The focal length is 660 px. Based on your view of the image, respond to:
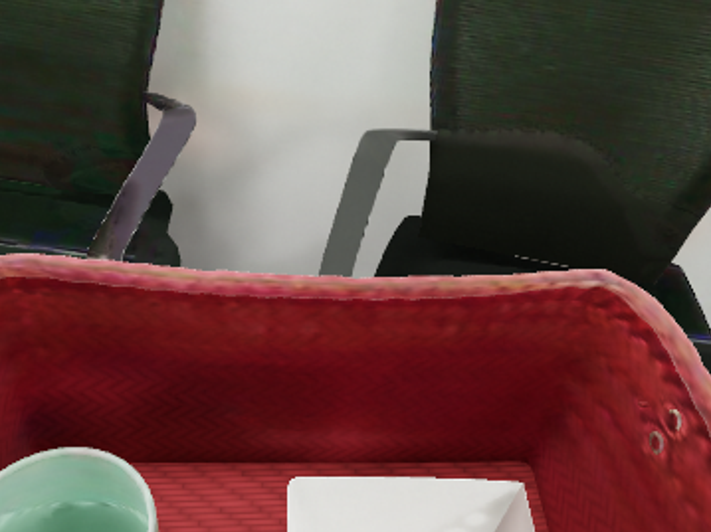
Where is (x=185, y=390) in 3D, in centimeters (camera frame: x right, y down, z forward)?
(-9.9, 7.4, 38.6)

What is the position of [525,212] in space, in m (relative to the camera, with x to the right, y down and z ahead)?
(0.243, -0.075, 0.934)

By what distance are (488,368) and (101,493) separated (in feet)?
0.731

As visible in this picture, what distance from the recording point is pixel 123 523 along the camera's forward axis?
35.1cm

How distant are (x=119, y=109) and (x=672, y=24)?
0.704 m

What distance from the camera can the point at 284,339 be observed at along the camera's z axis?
361 millimetres

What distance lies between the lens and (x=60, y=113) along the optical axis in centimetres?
90.3

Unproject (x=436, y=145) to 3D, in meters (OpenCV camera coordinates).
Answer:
(0.106, -0.155, 0.854)

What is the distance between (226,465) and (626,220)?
0.695m

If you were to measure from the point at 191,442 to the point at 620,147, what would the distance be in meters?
0.671

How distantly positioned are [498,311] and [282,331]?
11.9 cm

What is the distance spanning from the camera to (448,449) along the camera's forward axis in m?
0.442

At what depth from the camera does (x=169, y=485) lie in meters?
0.421

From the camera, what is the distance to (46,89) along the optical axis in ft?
2.889

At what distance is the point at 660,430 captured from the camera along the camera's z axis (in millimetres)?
336

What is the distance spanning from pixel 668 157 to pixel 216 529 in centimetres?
71.9

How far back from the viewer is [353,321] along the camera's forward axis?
0.356 m

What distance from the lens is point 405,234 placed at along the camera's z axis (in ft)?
3.554
